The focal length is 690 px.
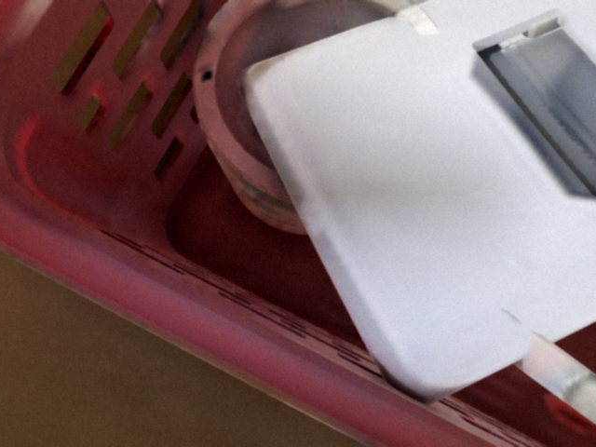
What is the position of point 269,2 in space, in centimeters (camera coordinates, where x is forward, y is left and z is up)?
(15.3, 0.6, 4.9)

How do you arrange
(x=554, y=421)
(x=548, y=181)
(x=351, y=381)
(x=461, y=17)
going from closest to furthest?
(x=351, y=381)
(x=548, y=181)
(x=461, y=17)
(x=554, y=421)

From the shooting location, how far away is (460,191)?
0.126 metres

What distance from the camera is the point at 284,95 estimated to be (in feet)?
0.458

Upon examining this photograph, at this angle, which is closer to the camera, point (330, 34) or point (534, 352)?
point (534, 352)

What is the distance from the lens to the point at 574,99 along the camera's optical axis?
5.66 inches

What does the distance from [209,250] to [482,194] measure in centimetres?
8.9

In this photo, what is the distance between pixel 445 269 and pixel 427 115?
0.036 m

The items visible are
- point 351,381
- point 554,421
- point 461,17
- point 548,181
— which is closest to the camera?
point 351,381

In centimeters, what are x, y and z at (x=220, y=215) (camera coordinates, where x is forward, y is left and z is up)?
(19.3, 2.2, 0.2)

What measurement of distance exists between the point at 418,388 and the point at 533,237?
0.035m

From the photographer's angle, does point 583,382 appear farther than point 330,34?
No

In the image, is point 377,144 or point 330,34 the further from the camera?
point 330,34

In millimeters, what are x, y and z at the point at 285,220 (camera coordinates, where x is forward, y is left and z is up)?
(169, 3, 1)

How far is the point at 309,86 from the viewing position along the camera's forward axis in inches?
5.54

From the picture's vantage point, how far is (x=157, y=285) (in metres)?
0.102

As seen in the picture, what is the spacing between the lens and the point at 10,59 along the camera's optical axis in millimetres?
109

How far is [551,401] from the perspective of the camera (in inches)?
7.36

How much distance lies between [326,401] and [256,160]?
5.8cm

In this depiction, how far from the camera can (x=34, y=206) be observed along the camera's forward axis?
4.12 inches

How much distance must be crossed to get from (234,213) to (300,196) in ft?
0.221

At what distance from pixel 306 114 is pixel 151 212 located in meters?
0.061

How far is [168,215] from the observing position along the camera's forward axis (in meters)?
0.190
